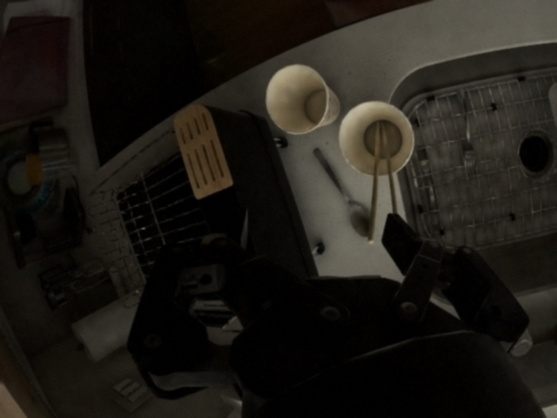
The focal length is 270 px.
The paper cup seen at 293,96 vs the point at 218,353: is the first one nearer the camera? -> no
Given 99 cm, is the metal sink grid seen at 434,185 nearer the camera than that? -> yes
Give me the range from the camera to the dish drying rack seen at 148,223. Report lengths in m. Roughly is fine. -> 0.61 m
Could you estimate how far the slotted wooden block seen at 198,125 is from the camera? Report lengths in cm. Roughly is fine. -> 30 cm
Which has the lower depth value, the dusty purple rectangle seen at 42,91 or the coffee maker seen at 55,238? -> the dusty purple rectangle
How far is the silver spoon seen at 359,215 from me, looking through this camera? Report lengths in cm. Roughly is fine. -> 43 cm
